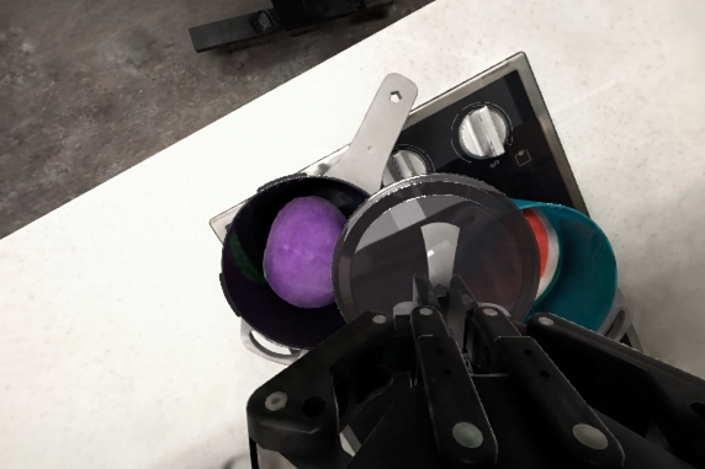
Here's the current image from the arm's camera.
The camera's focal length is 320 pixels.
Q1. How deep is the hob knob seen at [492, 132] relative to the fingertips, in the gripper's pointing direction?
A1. 11.1 centimetres.

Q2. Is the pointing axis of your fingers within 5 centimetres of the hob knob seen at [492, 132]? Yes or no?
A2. No.

